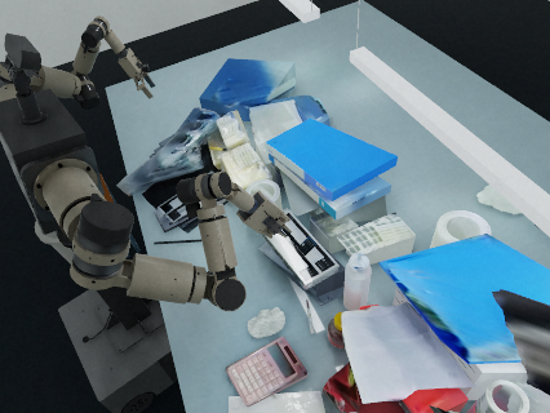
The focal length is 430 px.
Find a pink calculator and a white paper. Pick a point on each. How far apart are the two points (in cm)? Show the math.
Pink calculator: at (280, 360), depth: about 111.1 cm
White paper: at (381, 360), depth: about 100.0 cm
Gap across the image: about 22.2 cm
Depth gap = 111.1 - 100.0 = 11.1 cm
Straight-line distance = sqrt(gap across the image^2 + depth gap^2) = sqrt(22.2^2 + 11.1^2) = 24.8 cm
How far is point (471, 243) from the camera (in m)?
1.038
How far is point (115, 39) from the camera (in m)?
1.582
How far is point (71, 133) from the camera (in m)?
1.072
